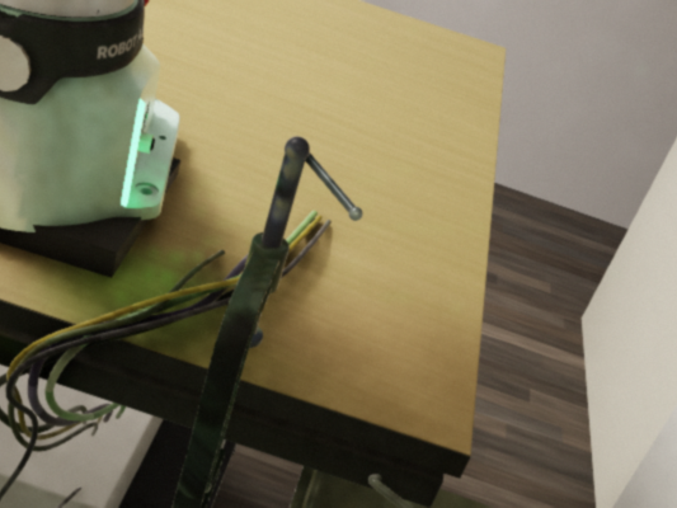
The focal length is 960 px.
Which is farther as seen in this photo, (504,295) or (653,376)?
(504,295)

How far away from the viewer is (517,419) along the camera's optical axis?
190.5cm

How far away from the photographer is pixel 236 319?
20.49 inches

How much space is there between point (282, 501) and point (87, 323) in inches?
41.81

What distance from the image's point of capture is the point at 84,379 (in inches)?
23.08

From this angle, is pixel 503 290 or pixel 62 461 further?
pixel 503 290

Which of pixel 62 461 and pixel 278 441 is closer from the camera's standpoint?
pixel 278 441

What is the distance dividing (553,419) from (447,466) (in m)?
1.422

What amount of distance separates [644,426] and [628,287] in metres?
0.443

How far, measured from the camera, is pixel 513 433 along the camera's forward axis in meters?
1.864

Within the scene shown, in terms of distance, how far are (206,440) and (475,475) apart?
1.250 metres

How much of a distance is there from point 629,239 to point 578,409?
0.415 m

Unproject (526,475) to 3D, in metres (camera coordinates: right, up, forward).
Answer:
(0.347, -0.409, 1.771)

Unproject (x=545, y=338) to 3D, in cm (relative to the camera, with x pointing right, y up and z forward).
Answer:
(47.2, -19.3, 218.9)

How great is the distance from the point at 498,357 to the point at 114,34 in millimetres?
1612

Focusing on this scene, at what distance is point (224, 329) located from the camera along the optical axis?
520 mm

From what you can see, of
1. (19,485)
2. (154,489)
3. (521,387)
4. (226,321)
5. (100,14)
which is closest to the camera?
(226,321)

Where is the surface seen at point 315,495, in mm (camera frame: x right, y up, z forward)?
(-20, -214, 845)

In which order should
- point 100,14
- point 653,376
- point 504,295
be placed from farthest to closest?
point 504,295 → point 653,376 → point 100,14

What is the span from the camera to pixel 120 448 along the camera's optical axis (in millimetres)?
1243

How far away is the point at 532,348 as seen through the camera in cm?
213.8

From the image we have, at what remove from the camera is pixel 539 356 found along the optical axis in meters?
2.119

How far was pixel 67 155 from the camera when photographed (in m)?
0.599
